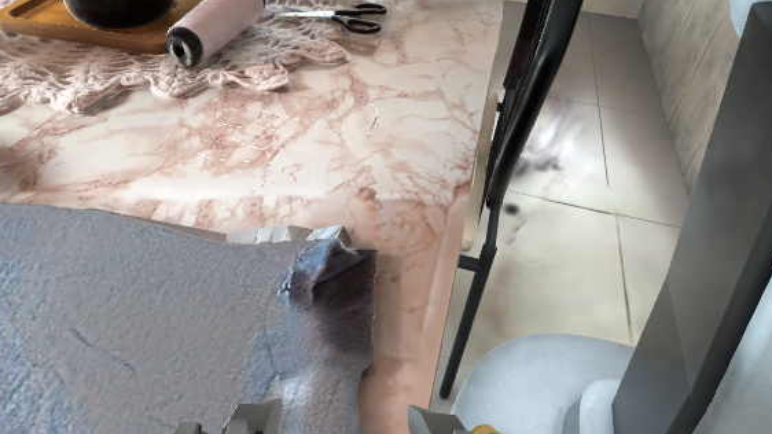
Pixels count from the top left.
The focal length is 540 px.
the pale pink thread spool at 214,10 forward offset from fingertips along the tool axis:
28 centimeters
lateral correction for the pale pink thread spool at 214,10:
left
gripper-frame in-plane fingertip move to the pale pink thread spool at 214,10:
left: 12 centimeters, up: 29 centimeters
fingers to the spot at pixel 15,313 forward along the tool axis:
7 centimeters
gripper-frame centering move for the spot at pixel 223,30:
left: 11 centimeters, up: 27 centimeters
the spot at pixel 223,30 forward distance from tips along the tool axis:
29 centimeters
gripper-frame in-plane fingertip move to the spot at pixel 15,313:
left: 18 centimeters, up: 3 centimeters
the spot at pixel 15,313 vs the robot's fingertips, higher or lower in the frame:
higher
